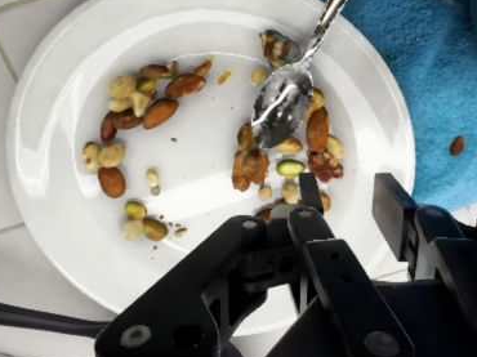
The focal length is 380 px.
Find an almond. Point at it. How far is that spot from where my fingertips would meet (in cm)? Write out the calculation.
Where the fingertips would meet: pixel (343, 193), depth: about 17.1 cm
Almond: pixel (161, 111), depth: about 19.8 cm
Ahead = object depth - fingertip depth = 19.8 - 17.1 = 2.7 cm
Right of the fingertips: about -9.2 cm
Down from the fingertips: about -3.9 cm
Total distance = sqrt(ahead^2 + right^2 + down^2) = sqrt(2.7^2 + (-9.2)^2 + (-3.9)^2) = 10.4 cm
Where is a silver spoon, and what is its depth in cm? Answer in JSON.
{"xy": [288, 85], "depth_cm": 19.7}
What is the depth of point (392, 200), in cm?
14.5
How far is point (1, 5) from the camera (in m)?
0.190
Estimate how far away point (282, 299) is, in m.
0.228
